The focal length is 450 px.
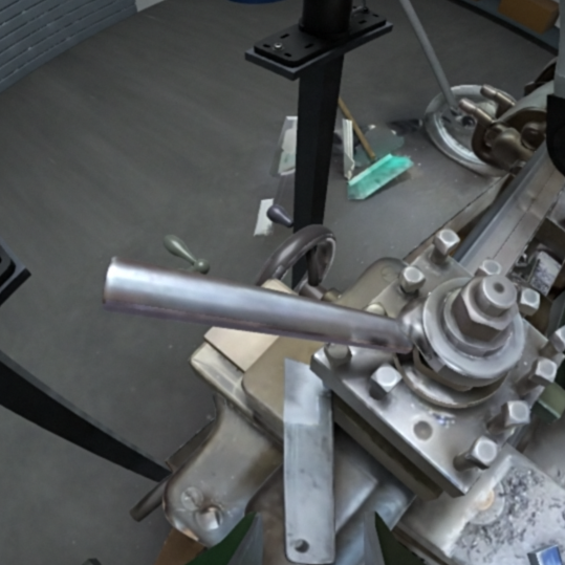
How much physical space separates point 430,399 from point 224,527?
16.3 centimetres

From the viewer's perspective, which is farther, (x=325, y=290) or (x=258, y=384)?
(x=325, y=290)

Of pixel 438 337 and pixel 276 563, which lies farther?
pixel 276 563

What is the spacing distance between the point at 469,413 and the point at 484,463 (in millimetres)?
32

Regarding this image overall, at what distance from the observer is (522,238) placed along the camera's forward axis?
14.52 inches

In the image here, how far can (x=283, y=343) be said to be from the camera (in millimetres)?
263

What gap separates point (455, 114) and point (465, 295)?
1.942 metres

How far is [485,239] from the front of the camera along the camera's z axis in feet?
1.198

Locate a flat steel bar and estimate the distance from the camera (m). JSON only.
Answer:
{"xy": [307, 522], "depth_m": 0.171}

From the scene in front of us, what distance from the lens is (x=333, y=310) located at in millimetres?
135

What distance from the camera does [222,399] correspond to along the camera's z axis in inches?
11.02

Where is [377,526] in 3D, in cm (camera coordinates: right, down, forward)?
(3.1, 8.2, 13.4)

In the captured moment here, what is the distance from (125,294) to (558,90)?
1.021 ft

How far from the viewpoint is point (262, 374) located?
25.3 cm

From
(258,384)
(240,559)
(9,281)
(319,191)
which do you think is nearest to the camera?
(240,559)

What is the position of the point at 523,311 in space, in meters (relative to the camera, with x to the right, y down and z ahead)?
(0.091, 0.009, 0.154)

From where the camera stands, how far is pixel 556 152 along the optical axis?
0.283 m

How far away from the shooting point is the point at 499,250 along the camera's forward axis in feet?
1.193
